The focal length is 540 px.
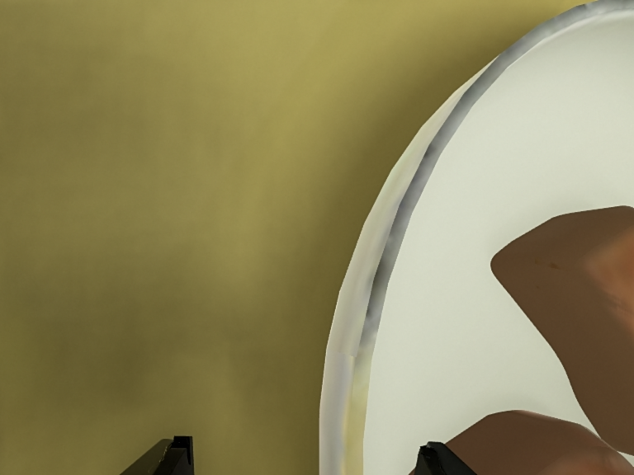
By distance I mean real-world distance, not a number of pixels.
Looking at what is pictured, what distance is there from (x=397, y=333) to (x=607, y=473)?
0.191 ft

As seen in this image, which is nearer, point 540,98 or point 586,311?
point 586,311

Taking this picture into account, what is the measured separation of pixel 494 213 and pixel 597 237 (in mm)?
25

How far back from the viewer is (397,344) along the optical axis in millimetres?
128

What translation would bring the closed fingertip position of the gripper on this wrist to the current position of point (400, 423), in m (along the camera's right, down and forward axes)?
(0.022, 0.004, 0.034)

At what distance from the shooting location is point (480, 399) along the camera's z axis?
138 mm

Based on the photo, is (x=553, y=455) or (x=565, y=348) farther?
(x=565, y=348)

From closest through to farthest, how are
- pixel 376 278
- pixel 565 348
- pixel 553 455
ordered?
pixel 376 278 < pixel 553 455 < pixel 565 348

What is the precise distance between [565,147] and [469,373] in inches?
2.88

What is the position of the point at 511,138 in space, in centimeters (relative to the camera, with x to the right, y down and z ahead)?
(5.3, -2.7, 14.8)

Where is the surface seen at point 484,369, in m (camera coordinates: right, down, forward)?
(0.043, 0.034, 0.139)

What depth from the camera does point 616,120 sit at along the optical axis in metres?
0.167

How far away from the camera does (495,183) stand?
14.6cm

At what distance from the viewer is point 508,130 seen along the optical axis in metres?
0.146

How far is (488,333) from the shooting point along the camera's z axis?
0.462 ft

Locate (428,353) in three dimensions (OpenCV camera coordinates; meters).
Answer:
(0.027, 0.028, 0.132)

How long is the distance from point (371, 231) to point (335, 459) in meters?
0.041

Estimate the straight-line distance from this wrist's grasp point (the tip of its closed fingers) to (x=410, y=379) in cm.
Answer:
4.5

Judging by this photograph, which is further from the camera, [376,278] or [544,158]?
[544,158]

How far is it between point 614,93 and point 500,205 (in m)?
0.057

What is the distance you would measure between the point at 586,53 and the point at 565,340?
0.077 m

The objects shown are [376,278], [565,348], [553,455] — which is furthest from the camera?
[565,348]

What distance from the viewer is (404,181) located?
10.1 centimetres

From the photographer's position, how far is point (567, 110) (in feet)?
0.515

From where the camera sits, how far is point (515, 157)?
5.89 inches
